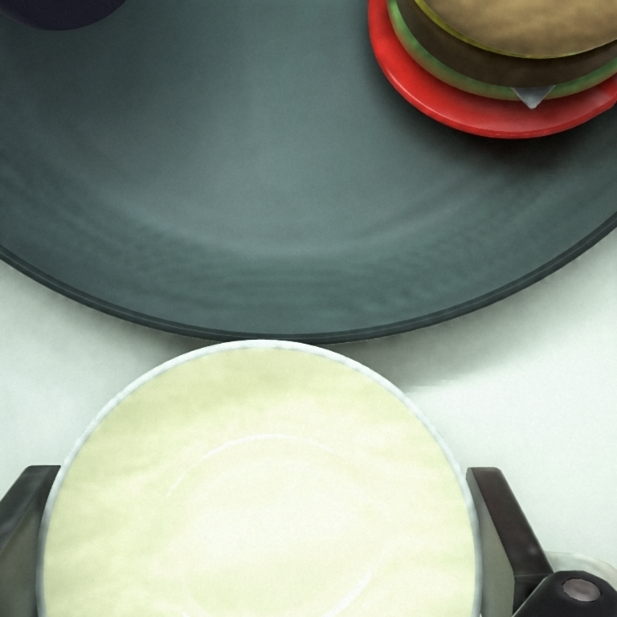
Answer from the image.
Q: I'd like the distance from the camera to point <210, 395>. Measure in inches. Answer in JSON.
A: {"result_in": 6.3}
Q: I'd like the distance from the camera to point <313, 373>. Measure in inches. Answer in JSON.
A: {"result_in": 6.0}
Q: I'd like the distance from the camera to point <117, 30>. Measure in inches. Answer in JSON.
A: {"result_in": 8.7}
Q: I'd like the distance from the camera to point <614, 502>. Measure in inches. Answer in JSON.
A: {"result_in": 8.0}
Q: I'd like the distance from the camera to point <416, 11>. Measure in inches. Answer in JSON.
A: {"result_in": 6.9}
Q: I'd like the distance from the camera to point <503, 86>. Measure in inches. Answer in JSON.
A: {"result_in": 7.1}
